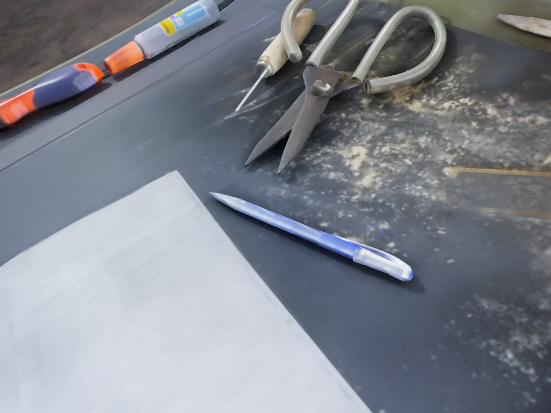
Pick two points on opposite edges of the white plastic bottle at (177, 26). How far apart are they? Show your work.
Physical size ≈ 2.5 cm
Edge pixels: (171, 15), (184, 39)
Apparent size = √((184 − 171)² + (39 − 15)²) = 27 px
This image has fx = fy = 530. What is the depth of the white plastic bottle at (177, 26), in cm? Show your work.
Distance from the camera = focal length × physical size ÷ apparent size = 530 × 2.5 ÷ 27 = 49.1 cm
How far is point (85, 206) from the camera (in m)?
0.371
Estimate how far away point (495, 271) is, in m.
0.297
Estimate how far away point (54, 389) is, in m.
0.272
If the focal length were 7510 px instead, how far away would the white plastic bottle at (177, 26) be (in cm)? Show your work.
Distance from the camera = focal length × physical size ÷ apparent size = 7510 × 2.5 ÷ 27 = 695.4 cm
